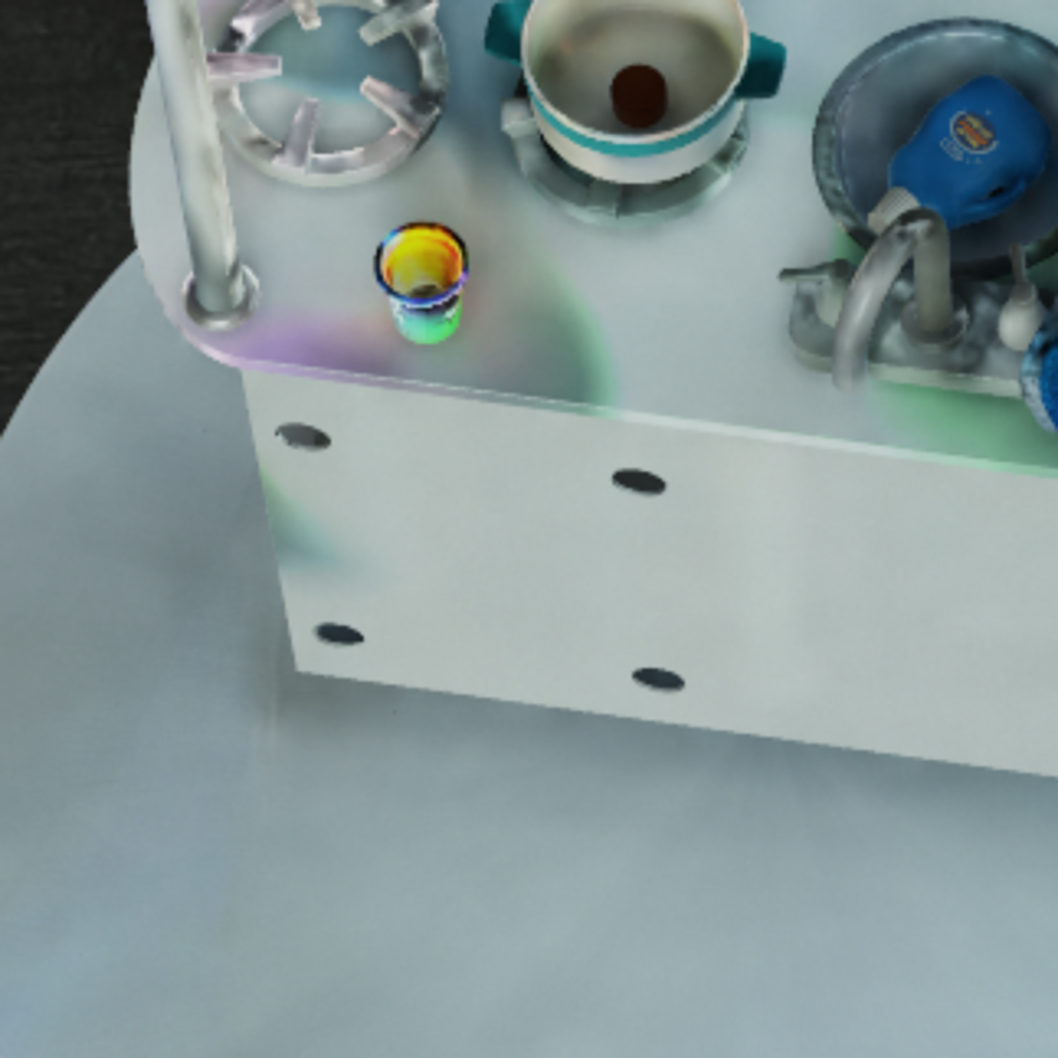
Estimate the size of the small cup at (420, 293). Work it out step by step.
Actual size ≈ 6.7 cm
Edge pixels: (420, 223), (420, 343)
Size in the image = 343 - 223 = 120 px
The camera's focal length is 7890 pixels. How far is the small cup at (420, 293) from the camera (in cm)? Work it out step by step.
Depth = focal length · actual size / size in the image = 7890 · 6.7 / 120 = 440.5 cm
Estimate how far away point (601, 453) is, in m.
4.315
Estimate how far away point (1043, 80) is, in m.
4.384
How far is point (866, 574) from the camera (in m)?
4.387
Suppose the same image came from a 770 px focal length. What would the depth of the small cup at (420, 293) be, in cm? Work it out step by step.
Depth = focal length · actual size / size in the image = 770 · 6.7 / 120 = 43.0 cm
